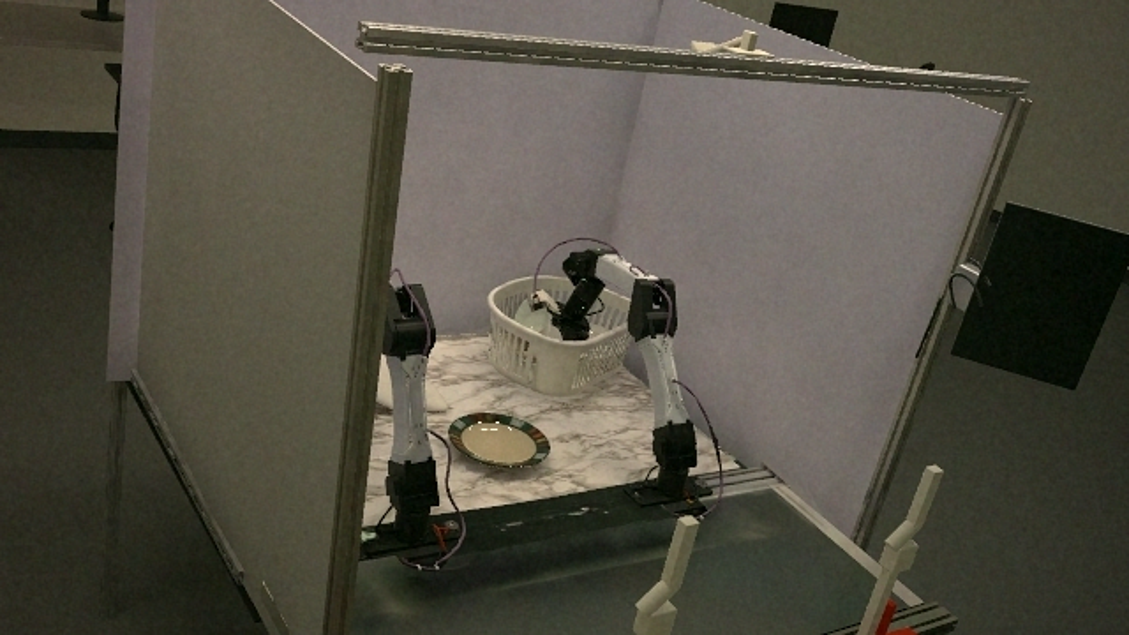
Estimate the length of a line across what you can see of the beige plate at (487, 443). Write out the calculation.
Actual size ≈ 22.0 cm
Opposite edges: (450, 440), (548, 440)
Apparent size = 548 − 450 = 98 px
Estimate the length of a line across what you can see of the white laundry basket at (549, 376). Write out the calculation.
Actual size ≈ 36.4 cm
Opposite edges: (490, 327), (627, 350)
Apparent size = √((627 − 490)² + (350 − 327)²) = 139 px
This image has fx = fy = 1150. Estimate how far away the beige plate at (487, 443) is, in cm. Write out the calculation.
Depth = focal length × actual size ÷ apparent size = 1150 × 22.0 ÷ 98 = 258.2 cm
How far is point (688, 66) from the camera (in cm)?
160.2
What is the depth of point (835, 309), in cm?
247.1
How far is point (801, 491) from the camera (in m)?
2.580
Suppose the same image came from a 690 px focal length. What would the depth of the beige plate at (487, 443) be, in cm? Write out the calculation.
Depth = focal length × actual size ÷ apparent size = 690 × 22.0 ÷ 98 = 154.9 cm
